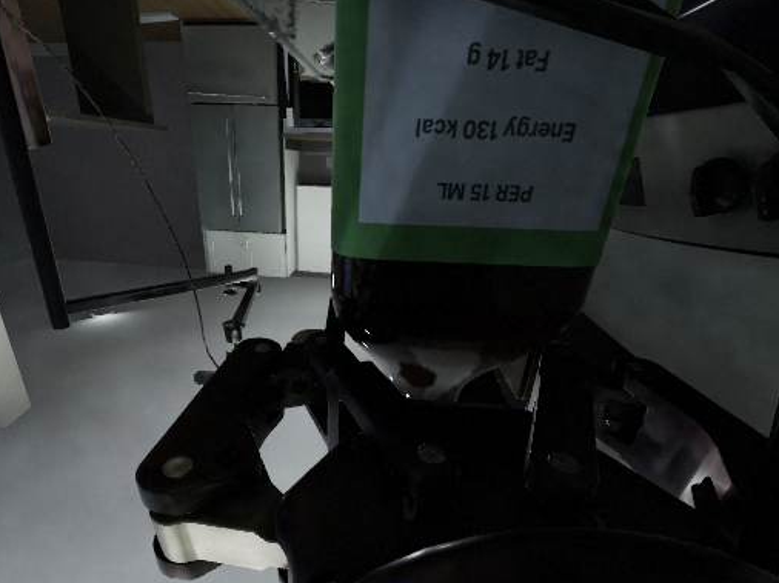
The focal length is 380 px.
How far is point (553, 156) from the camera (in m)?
0.085
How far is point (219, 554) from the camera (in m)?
0.077
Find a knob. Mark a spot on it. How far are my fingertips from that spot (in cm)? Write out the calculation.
Where the fingertips would meet: at (417, 314), depth ~ 17.3 cm
Knob: at (730, 179), depth ~ 37.2 cm
Forward = object depth - fingertip depth = 37.2 - 17.3 = 19.9 cm
Right of the fingertips ~ 34.8 cm
Down from the fingertips ~ -13.3 cm
Distance = sqrt(forward**2 + right**2 + down**2) = sqrt(19.9**2 + 34.8**2 + (-13.3)**2) = 42.2 cm
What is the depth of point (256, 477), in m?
0.079
